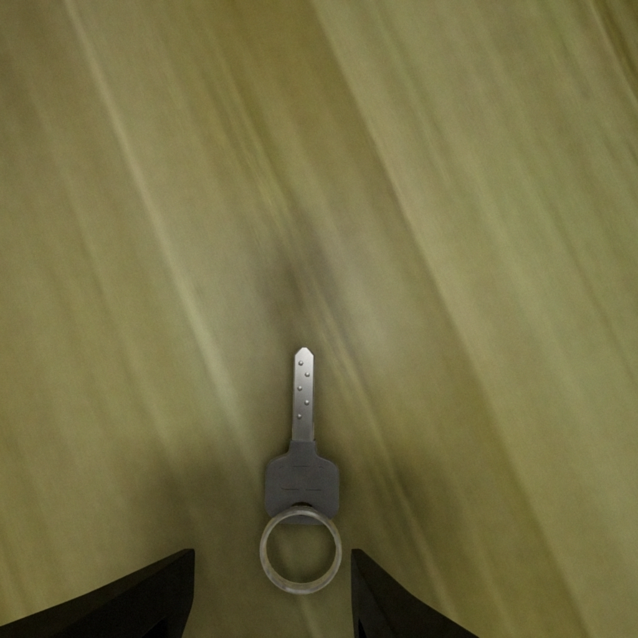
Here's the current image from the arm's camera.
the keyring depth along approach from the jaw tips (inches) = 0.9
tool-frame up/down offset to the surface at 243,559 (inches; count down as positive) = 0.6
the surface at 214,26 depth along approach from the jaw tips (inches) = 0.9
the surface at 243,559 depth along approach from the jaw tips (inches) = 1.1
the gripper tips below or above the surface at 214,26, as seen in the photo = below
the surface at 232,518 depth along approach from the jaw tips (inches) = 1.1
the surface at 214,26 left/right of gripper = left
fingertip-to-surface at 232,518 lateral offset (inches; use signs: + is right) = -0.7
